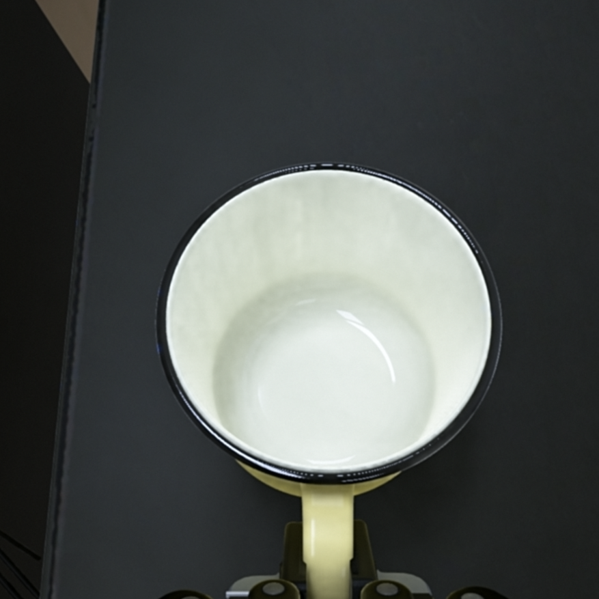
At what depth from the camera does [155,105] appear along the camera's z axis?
0.314m

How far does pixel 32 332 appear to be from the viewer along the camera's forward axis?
0.587 metres

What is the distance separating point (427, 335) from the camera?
24.4 cm

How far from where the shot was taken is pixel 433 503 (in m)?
0.265

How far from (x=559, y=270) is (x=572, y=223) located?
0.023 meters

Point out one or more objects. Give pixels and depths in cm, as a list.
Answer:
- yellow cup (350,384): 25.6 cm

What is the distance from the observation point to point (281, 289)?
0.261 metres

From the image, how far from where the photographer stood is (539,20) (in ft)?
1.031

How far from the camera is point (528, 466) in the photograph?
26.6 cm

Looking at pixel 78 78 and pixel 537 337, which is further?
pixel 78 78

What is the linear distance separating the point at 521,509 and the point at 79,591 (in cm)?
18.1

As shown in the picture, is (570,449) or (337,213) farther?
(570,449)

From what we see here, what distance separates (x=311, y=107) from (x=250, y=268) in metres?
0.112

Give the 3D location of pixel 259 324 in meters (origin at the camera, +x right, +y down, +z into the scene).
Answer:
(-0.016, 0.010, 0.262)

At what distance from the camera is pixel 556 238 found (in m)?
0.288

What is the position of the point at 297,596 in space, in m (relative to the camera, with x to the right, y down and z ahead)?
(0.000, 0.067, 0.147)

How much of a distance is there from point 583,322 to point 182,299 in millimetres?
179

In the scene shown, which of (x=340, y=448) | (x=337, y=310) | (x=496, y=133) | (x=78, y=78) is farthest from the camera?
(x=78, y=78)
